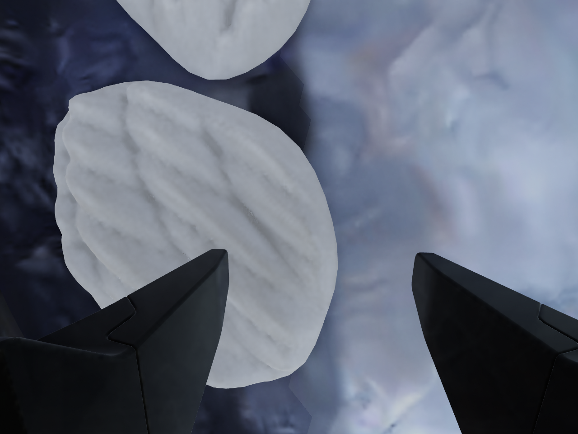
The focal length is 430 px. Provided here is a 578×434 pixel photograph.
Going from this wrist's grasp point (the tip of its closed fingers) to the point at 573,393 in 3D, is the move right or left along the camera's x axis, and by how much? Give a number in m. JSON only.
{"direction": "right", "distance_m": 0.028}

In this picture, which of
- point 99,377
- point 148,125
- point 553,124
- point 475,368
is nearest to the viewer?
point 99,377

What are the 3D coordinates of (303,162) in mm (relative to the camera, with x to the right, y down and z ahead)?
(6, -24, 185)

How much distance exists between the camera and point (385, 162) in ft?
0.626

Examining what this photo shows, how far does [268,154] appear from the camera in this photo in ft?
0.518

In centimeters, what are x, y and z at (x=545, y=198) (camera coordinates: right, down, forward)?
(11.1, -0.8, 18.4)

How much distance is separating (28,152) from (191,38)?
3.75 inches

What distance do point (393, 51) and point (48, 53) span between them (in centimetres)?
15.9

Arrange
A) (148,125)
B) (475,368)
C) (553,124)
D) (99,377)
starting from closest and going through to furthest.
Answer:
(99,377)
(475,368)
(148,125)
(553,124)

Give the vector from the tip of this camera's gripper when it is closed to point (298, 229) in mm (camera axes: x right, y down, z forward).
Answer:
(-5, -9, 45)

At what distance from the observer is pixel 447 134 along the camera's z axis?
0.606 feet

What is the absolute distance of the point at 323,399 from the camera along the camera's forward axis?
0.650ft

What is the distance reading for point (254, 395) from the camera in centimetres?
20.3

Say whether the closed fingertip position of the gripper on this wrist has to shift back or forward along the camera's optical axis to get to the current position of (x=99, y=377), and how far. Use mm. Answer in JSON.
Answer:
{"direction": "back", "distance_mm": 61}

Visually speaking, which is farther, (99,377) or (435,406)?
(435,406)

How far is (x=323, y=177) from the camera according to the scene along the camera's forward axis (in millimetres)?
194

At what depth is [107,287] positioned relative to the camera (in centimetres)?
17.0

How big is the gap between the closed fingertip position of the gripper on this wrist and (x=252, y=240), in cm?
6.1

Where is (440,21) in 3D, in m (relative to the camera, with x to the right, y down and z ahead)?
(0.067, -0.086, 0.187)

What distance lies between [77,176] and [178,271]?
93 millimetres

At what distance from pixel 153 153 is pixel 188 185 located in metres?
0.018

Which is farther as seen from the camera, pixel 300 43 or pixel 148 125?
pixel 300 43

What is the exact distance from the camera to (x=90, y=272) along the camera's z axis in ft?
0.564

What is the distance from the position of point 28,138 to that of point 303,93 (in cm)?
12.9

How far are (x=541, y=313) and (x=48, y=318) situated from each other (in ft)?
0.636

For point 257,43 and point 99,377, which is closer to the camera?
point 99,377

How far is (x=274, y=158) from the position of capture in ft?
0.519
